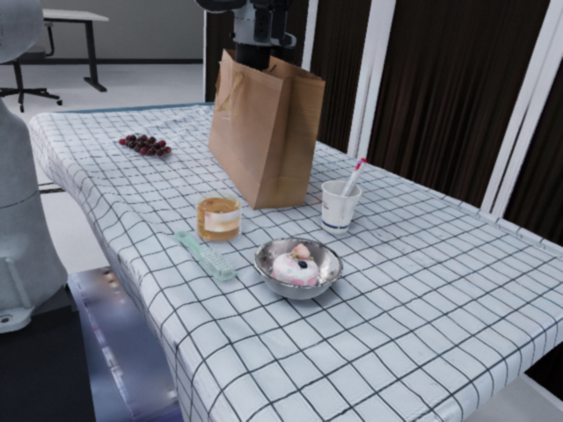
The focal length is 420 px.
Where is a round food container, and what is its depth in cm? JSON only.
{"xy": [210, 223], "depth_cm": 71.8}
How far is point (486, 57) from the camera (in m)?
1.111
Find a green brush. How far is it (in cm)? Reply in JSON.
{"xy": [212, 258], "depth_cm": 66.7}
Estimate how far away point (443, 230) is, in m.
0.866
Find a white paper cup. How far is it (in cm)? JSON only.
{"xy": [336, 220], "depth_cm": 79.4}
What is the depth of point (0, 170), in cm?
45.4
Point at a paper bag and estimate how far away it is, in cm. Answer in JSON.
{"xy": [276, 149], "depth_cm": 84.1}
